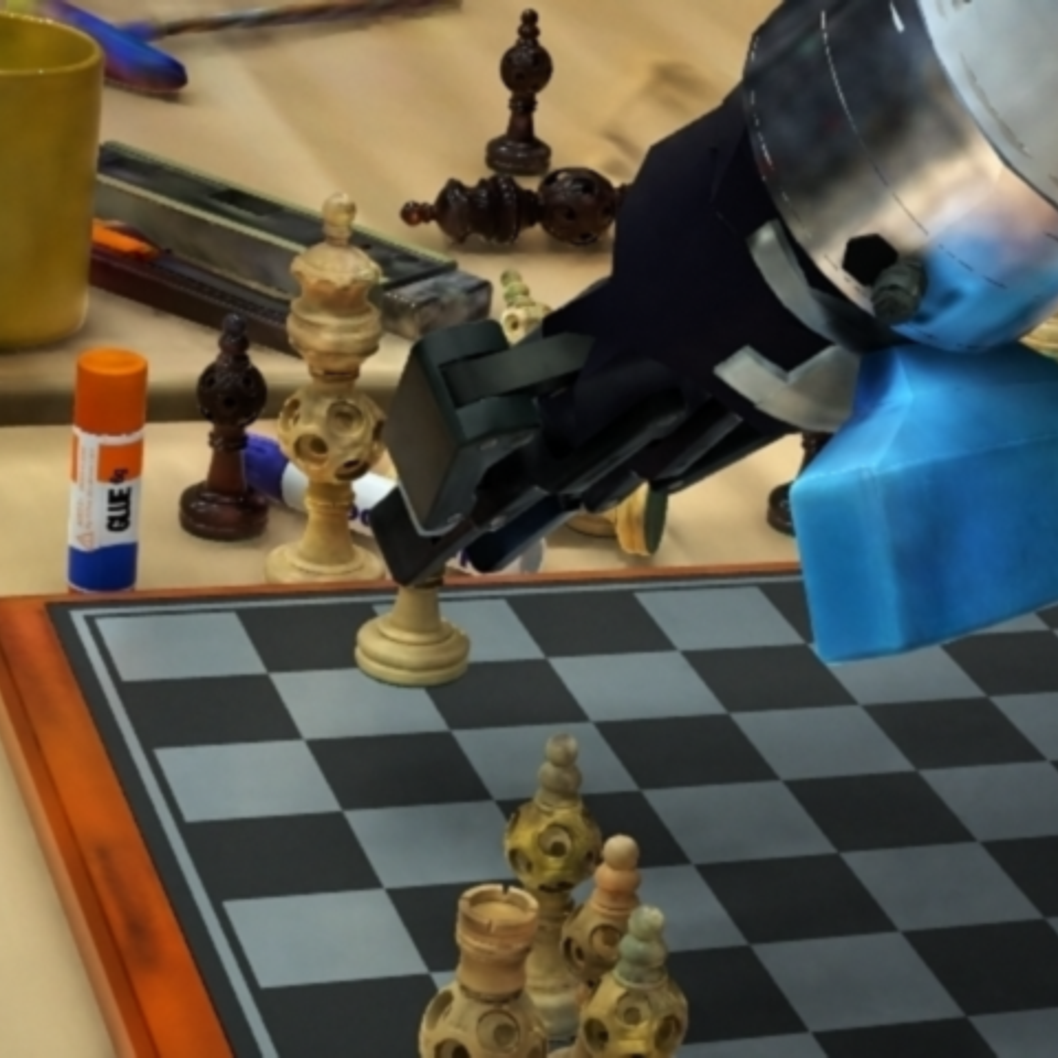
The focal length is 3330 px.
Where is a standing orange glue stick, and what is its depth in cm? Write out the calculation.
Position in the image: (109, 560)
Endpoints: (70, 508), (140, 511)
Apparent span = √((140 − 70)² + (511 − 508)²) = 70 px
Physical span ≈ 2.0 cm
Depth = focal length × physical span ÷ apparent span = 3330 × 2.0 ÷ 70 = 95.1 cm
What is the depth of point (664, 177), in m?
0.718
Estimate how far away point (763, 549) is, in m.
1.069
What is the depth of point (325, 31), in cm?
159.2
